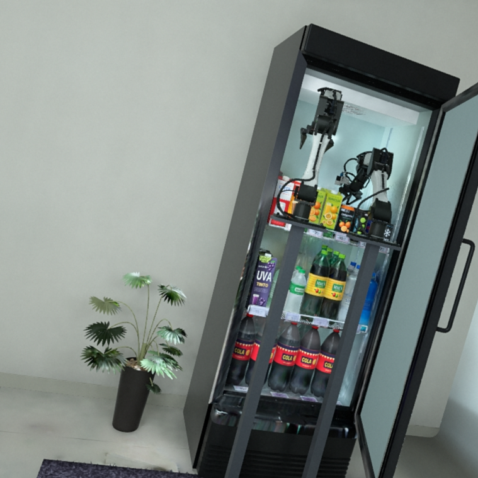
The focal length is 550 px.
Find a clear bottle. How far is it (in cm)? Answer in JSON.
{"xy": [291, 302], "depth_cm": 240.2}
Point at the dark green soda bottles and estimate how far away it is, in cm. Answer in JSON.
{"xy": [311, 301], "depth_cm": 242.4}
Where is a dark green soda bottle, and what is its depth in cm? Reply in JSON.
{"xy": [328, 312], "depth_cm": 245.7}
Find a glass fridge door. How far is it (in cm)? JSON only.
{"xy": [422, 279], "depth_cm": 199.9}
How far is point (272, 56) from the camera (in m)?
2.663
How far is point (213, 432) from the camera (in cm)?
226.9
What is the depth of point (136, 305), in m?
2.792
